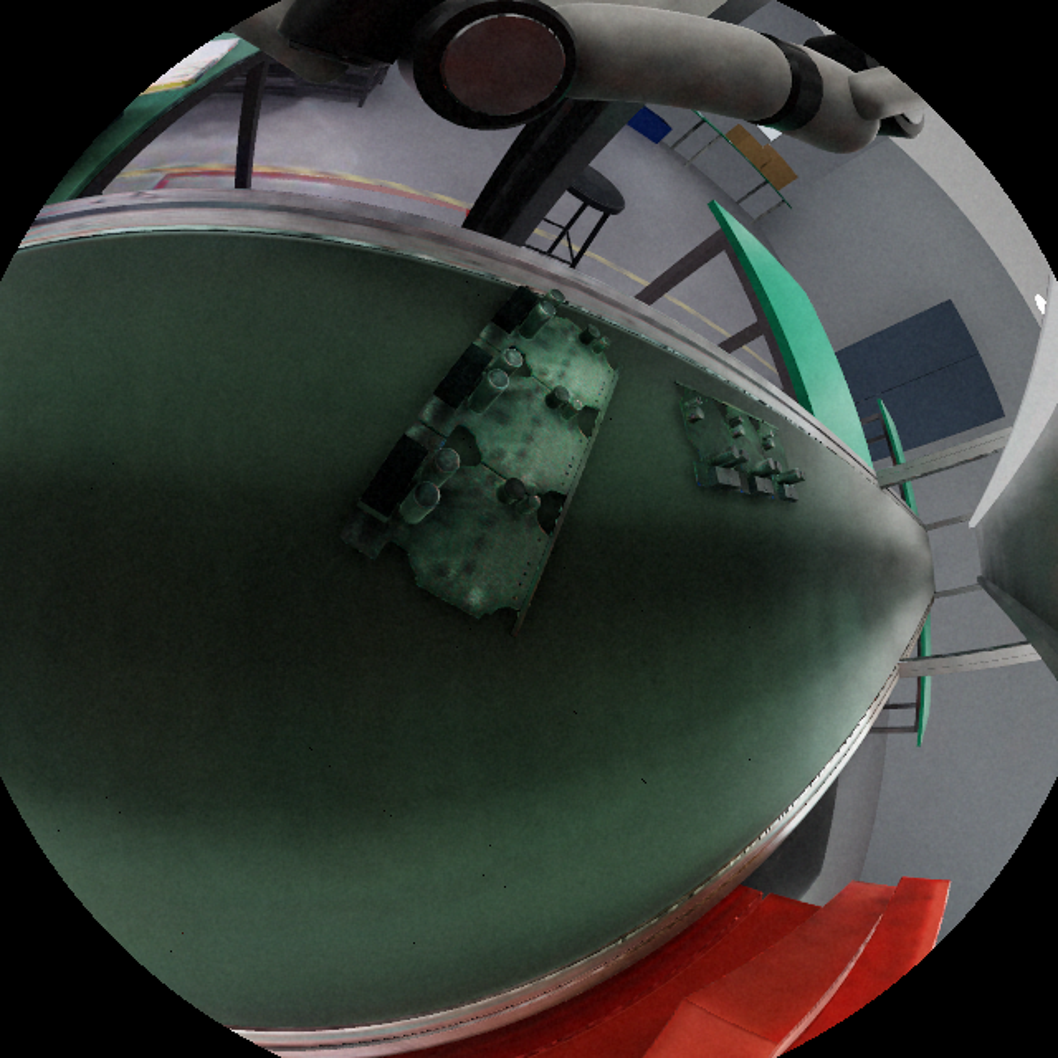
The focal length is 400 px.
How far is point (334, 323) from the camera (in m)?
0.153
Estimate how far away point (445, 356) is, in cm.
17.9
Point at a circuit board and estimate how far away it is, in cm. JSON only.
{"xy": [471, 554], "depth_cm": 16.2}
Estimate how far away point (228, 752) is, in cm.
9.9
